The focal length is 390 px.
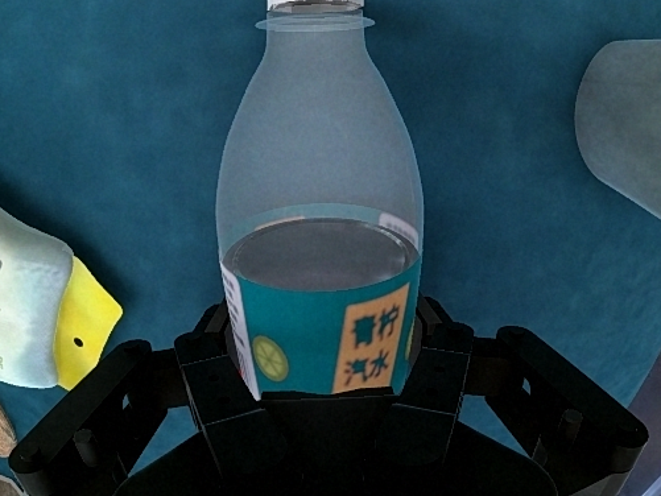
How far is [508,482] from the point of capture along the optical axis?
0.055m

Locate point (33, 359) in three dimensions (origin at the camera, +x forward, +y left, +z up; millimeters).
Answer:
(150, 148, -54)

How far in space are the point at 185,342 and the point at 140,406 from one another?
0.082 ft

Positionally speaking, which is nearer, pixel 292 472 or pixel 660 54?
pixel 292 472

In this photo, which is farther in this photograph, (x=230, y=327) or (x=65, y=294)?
(x=65, y=294)

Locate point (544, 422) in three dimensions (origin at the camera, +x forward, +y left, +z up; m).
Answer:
(0.081, -0.054, -0.043)

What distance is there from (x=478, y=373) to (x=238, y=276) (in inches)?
2.91

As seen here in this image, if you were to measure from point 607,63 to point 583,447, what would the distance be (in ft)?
0.457

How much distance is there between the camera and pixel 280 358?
103mm

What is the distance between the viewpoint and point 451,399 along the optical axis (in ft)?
0.235

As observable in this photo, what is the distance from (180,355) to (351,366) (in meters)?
0.047

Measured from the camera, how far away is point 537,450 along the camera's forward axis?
72mm

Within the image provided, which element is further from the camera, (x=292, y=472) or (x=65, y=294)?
(x=65, y=294)

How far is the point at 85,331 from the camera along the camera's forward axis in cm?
16.0

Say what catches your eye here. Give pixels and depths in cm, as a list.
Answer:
- soda bottle (360, 203): 8.6 cm

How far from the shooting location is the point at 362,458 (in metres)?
0.065

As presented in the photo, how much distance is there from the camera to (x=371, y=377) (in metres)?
0.108

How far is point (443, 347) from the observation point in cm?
10.1
